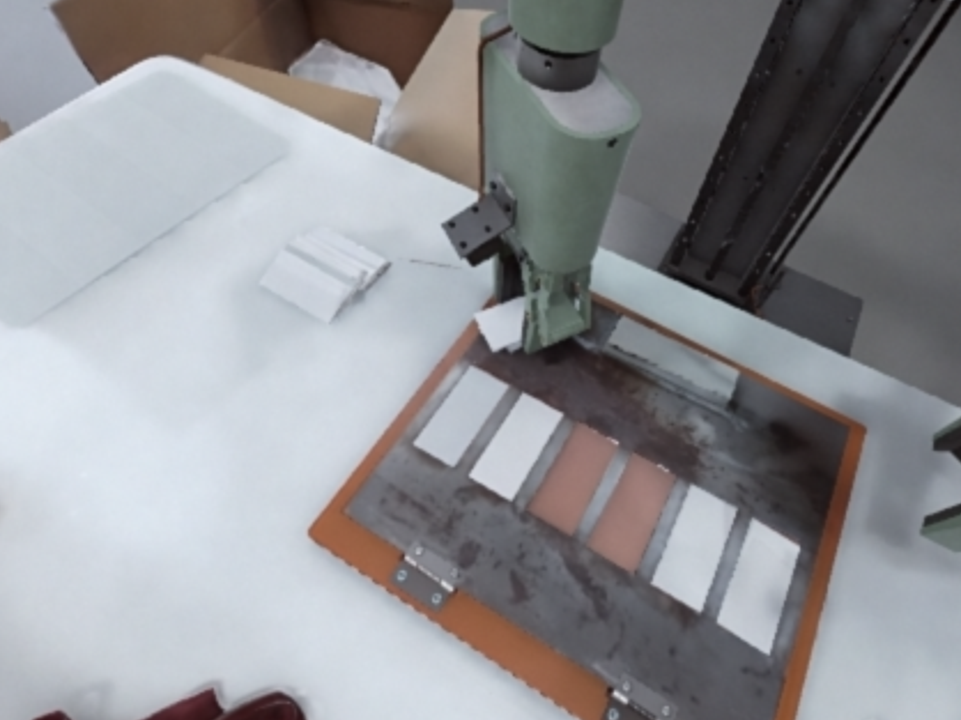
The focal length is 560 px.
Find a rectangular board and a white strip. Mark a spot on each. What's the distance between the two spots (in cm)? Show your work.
Rectangular board: pixel (674, 412), depth ~ 42.0 cm
White strip: pixel (502, 454), depth ~ 39.3 cm
Difference in the image plane ~ 13.1 cm
Depth difference = 42.0 - 39.3 = 2.7 cm
Distance = sqrt(difference in the image plane**2 + depth difference**2) = sqrt(13.1**2 + 2.7**2) = 13.4 cm
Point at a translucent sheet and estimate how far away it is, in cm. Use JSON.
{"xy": [166, 148], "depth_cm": 54.1}
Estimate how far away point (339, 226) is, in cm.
51.2
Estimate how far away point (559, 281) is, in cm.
31.9
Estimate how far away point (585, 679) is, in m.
0.326
